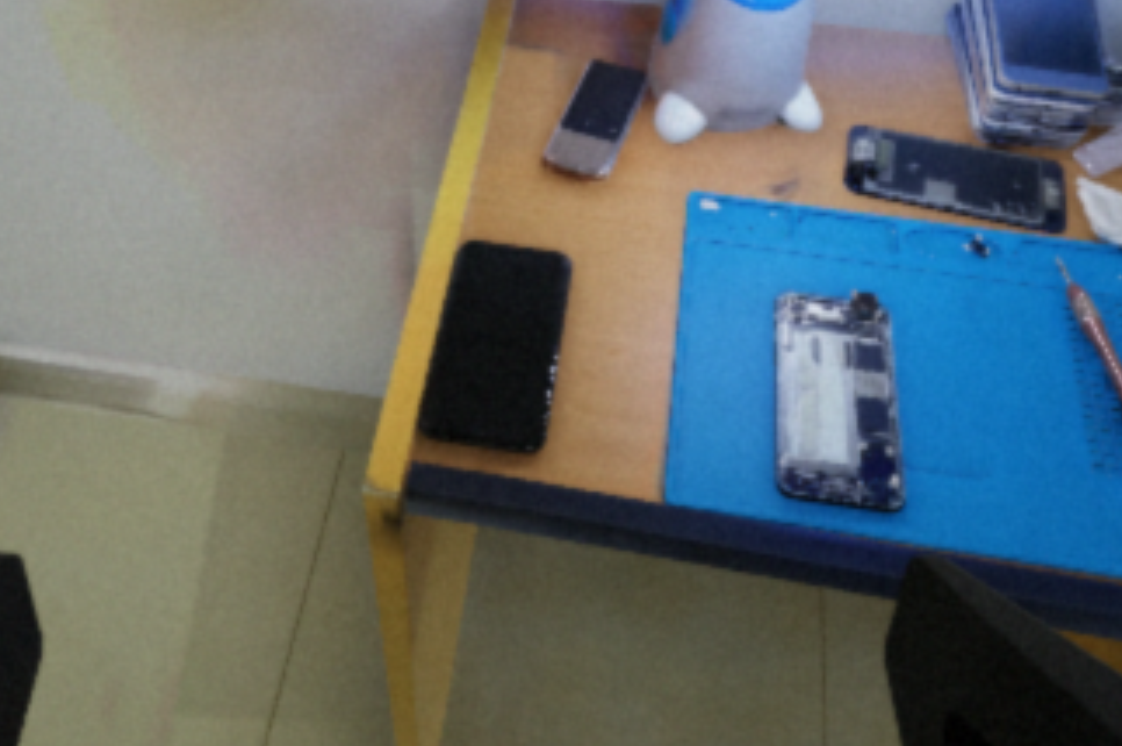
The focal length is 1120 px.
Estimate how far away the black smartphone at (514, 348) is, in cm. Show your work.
Actual size ≈ 6.9 cm
Edges: (439, 337), (560, 356)
Size in pixels = √((560 - 439)² + (356 - 337)²) = 122 px
Distance from the camera = focal length · actual size / size in pixels = 1120 · 6.9 / 122 = 63.3 cm
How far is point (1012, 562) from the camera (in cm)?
56.3
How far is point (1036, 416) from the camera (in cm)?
61.2
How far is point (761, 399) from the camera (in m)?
0.618
